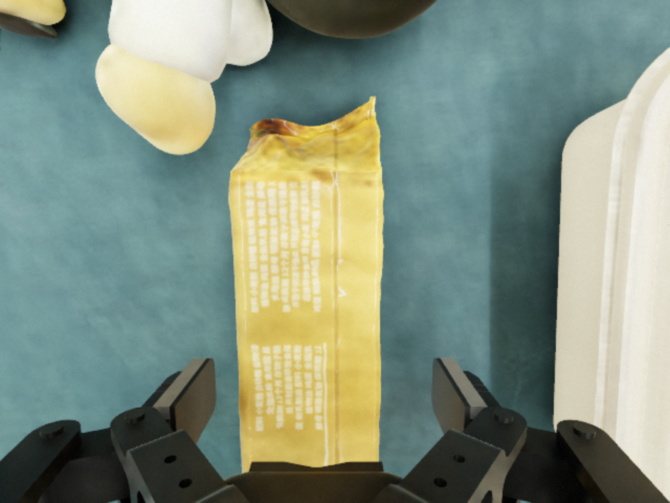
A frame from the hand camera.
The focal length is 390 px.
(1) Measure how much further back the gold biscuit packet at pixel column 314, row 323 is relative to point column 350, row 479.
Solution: About 0.044 meters.
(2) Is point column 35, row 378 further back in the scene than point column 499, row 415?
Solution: Yes.
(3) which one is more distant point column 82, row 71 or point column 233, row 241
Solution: It's point column 82, row 71.
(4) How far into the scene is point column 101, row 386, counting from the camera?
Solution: About 0.188 meters from the camera.
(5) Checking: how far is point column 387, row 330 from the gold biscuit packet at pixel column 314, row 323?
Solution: I get 0.063 meters.
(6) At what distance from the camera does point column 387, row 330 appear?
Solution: 0.181 meters from the camera.
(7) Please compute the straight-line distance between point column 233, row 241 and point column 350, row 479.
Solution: The distance is about 0.077 meters.
